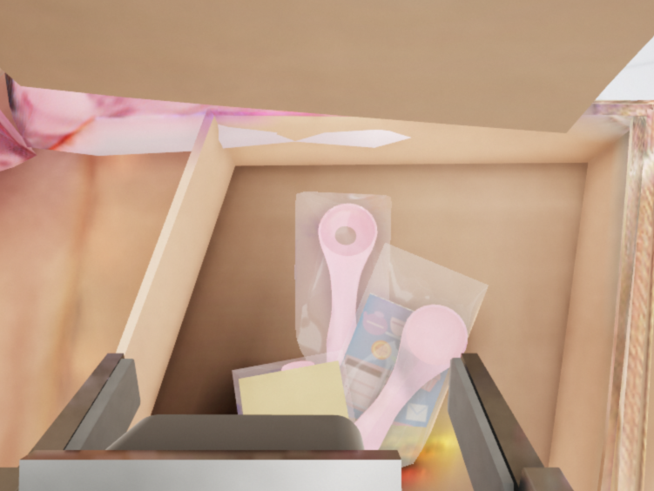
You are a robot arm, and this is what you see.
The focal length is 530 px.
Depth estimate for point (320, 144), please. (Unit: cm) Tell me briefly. Around 32.4 cm.
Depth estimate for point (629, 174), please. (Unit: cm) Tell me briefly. Around 29.3 cm.
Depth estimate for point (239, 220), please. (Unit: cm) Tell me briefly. Around 34.9 cm.
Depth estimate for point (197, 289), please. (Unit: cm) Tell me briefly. Around 33.6 cm.
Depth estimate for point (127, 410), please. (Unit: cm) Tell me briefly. Around 13.0 cm.
